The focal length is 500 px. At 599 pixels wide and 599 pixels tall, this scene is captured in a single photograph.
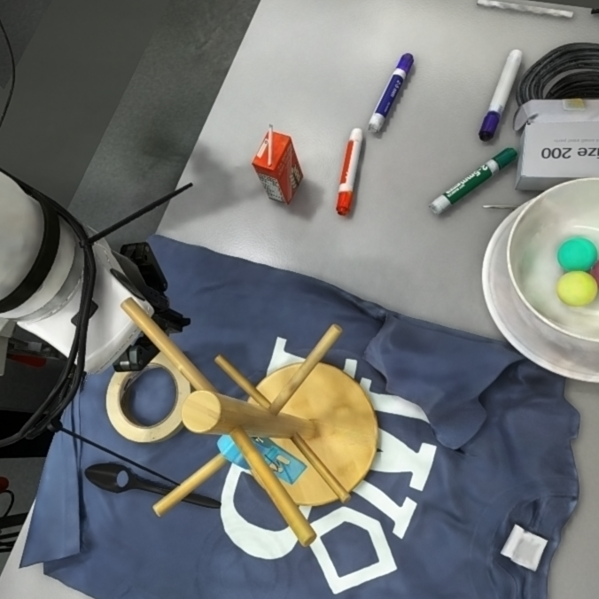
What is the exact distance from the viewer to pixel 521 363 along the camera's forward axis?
1.835 ft

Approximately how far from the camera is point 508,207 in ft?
2.044

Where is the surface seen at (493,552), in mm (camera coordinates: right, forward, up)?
(201, 517, -262)

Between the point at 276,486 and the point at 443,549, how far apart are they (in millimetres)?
356

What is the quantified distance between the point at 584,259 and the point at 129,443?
1.882ft

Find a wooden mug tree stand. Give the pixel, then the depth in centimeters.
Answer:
(344, 430), 57.2 centimeters

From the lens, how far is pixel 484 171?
0.625 m

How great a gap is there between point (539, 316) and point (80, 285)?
16.78 inches

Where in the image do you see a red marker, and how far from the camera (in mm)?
[346, 181], 656 mm

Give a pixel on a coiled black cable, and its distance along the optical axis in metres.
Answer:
[579, 81], 0.643 metres

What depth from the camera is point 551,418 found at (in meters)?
0.545

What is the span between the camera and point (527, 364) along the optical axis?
1.827 feet

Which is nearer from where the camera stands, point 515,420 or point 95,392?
point 515,420

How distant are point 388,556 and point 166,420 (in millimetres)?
296

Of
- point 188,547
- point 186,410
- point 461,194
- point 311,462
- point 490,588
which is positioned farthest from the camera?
point 461,194

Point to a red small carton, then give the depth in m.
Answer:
[288, 167], 0.636 m

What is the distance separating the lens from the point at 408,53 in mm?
696

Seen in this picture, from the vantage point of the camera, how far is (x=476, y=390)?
55.3 centimetres

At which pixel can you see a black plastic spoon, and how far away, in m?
[103,473], 0.619 m

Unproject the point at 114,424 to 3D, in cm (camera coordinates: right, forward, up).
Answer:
(-22.8, 61.3, -15.5)

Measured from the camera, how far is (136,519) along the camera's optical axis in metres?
0.601

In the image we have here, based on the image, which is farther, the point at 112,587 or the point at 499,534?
the point at 112,587
